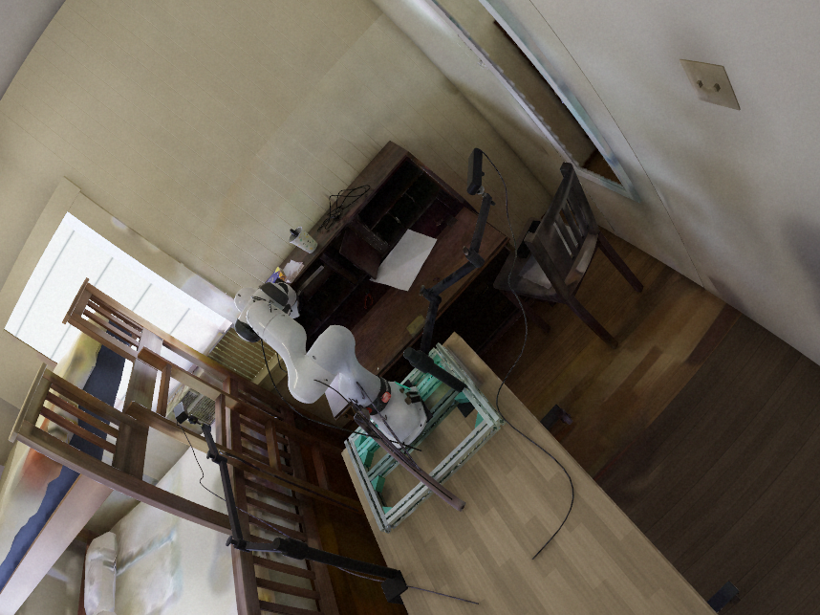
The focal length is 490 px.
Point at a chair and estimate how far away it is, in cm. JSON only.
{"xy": [548, 246], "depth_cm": 159.5}
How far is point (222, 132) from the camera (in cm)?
214.1
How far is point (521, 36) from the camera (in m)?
1.283
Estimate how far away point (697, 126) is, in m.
0.962
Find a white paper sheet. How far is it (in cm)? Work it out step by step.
Location: (400, 268)
Edge pixels: (389, 285), (418, 233)
Apparent size = sqrt((418 - 389)^2 + (285 - 233)^2) = 60 px
Real size: about 27.0 cm
Distance = focal length * real size / apparent size = 490 * 27.0 / 60 = 220.5 cm
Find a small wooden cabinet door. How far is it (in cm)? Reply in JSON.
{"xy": [351, 243], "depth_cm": 216.3}
